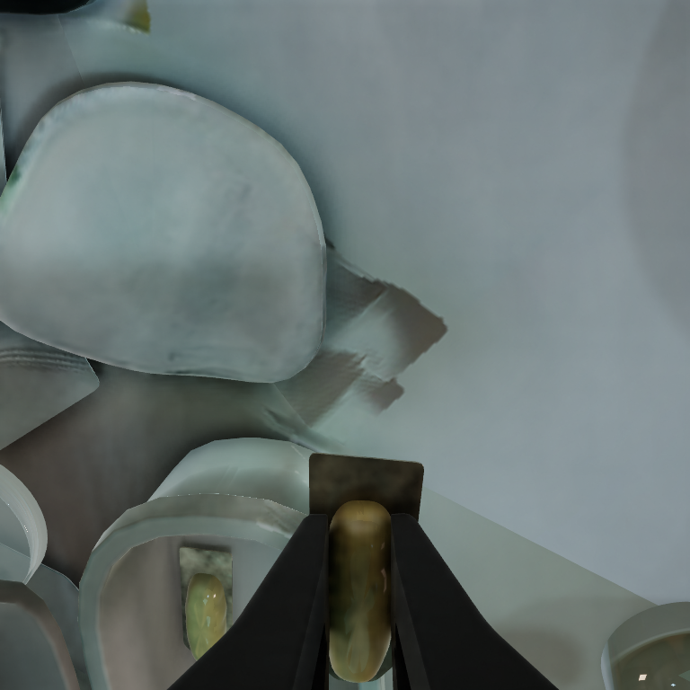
**How far into the scene is the yellow blister strip located at (206, 625), counting from the camera? Report lengths in centimeters. Format: JSON**
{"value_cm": 20.7}

**how far away is the spot at pixel (132, 181) from the camera in this shot
Report lengths in centimeters. Format: JSON**
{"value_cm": 14.7}

**Tell me the distance from the camera to the spot at pixel (138, 619). Report lengths in centimeters. Format: JSON**
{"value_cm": 19.3}

**Tell me if the spot at pixel (102, 685) is beyond 9.7 cm from the camera. Format: JSON**
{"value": true}

**For the spot at pixel (16, 634) and the spot at pixel (169, 662), which is farther from the camera? Format: JSON**
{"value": "spot at pixel (169, 662)"}

**Depth estimate for the spot at pixel (27, 338), please. Report lengths in centimeters. Format: JSON**
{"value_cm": 18.4}

**I'd like the distance from the camera to the spot at pixel (142, 677). Report lengths in centimeters. Format: JSON**
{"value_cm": 19.6}

**How distant is the spot at pixel (27, 338) from the yellow blister strip located at (206, 625)? Report lengths in centimeters. Format: JSON**
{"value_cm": 8.7}

